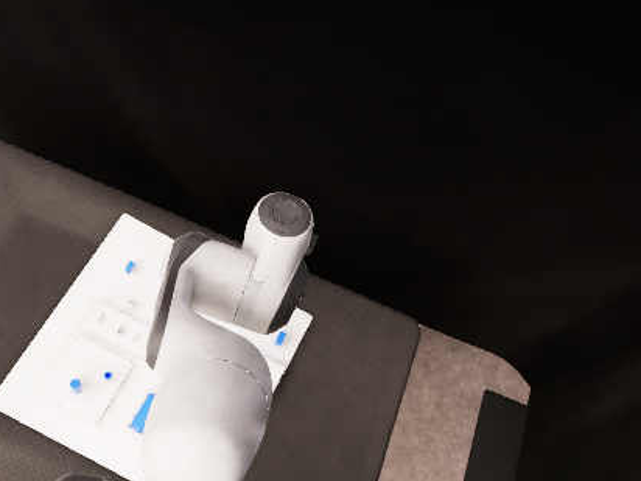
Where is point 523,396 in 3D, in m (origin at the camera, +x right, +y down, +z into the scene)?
(0.629, 0.482, 2.184)

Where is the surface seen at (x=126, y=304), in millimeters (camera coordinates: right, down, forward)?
(-327, 108, 1206)

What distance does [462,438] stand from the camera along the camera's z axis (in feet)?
6.842

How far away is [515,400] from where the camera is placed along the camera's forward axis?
7.072ft

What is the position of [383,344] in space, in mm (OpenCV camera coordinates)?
(115, 190, 1293)

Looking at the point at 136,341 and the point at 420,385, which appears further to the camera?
the point at 420,385

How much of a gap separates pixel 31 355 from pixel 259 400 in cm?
62.6

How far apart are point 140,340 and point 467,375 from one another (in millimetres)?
1263

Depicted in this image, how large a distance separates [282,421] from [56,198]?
1.812 feet

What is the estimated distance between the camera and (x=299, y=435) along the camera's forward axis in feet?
3.918

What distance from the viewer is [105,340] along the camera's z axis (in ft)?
3.858

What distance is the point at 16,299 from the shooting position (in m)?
1.176

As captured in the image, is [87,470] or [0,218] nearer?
[87,470]

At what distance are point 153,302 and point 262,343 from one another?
0.199 metres

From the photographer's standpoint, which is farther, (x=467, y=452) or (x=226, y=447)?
(x=467, y=452)

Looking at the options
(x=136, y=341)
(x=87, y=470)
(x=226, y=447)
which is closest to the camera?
(x=226, y=447)

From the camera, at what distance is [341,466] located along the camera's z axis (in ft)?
3.904

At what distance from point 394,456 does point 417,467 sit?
75mm

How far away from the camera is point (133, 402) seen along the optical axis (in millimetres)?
1147

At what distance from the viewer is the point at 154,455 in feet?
1.941

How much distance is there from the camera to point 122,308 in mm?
1203

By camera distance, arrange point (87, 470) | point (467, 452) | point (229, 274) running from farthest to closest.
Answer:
point (467, 452), point (87, 470), point (229, 274)

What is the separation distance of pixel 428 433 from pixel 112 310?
46.74 inches
